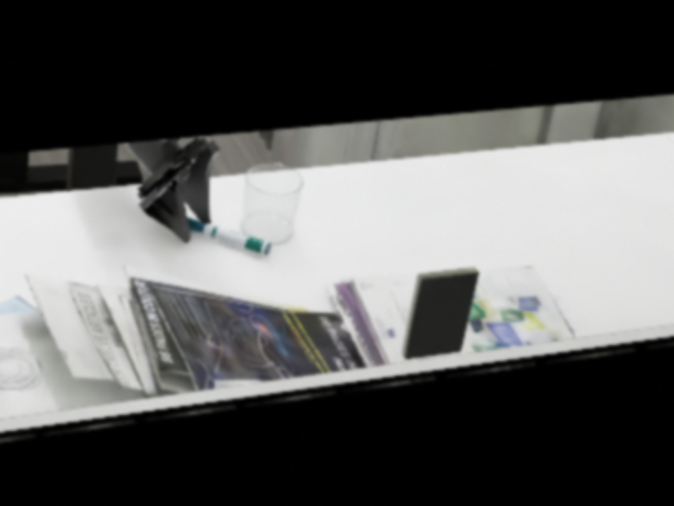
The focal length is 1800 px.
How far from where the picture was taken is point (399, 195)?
105.51 inches

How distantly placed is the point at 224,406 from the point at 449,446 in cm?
32.8

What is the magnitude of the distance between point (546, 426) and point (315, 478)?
0.31m

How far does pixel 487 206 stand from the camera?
8.825 ft

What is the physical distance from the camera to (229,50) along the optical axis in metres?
1.78

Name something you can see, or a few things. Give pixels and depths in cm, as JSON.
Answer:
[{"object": "white magazine", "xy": [108, 353], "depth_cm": 213.3}, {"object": "dark magazine", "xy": [151, 312], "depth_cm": 219.2}]

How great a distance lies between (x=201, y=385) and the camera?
2.11 m

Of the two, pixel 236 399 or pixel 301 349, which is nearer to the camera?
pixel 236 399

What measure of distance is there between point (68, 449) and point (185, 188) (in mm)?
608

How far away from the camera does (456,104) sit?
1.93 meters

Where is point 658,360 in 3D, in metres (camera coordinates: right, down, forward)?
(0.406, 0.135, 2.303)

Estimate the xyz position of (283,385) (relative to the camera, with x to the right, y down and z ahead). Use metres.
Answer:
(-0.063, 0.155, 2.116)

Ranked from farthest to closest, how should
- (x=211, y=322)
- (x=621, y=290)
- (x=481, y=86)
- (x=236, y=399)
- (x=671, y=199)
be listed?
(x=671, y=199), (x=621, y=290), (x=211, y=322), (x=236, y=399), (x=481, y=86)

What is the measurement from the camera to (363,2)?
5.925 feet

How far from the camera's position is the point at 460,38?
1.88 m

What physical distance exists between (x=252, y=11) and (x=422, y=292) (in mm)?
457

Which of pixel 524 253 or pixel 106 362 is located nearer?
pixel 106 362

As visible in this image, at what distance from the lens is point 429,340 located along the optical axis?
212.3 centimetres
